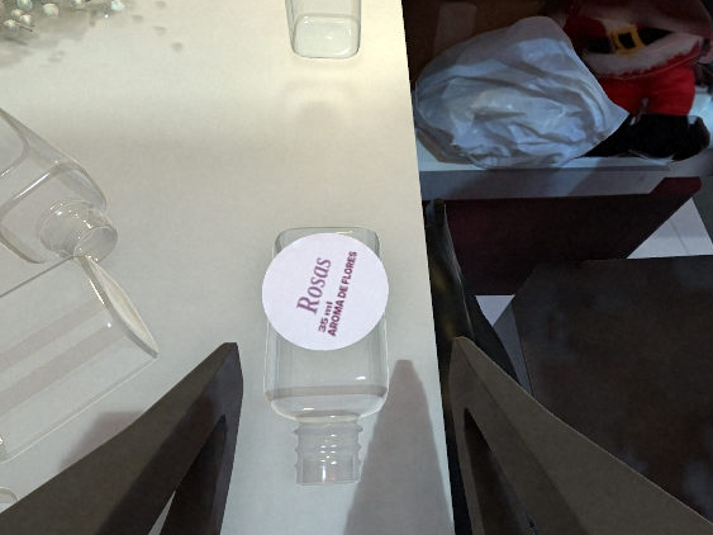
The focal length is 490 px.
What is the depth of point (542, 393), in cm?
68.2
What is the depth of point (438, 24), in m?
0.61
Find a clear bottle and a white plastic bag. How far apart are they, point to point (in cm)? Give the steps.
Clear bottle: at (293, 383), depth ≈ 10.5 cm
White plastic bag: at (480, 110), depth ≈ 57.1 cm
Gap in the image plane ≈ 21.6 cm
Depth gap = 57.1 - 10.5 = 46.6 cm
Straight-line distance = sqrt(gap in the image plane^2 + depth gap^2) = sqrt(21.6^2 + 46.6^2) = 51.4 cm
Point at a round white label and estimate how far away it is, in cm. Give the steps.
Position in the image: (333, 277)
Edge pixels: (262, 291), (388, 291)
Apparent size = 388 - 262 = 126 px
Physical size ≈ 3.0 cm
Depth = focal length * physical size / apparent size = 490 * 3.0 / 126 = 11.7 cm
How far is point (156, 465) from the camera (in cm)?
6.5
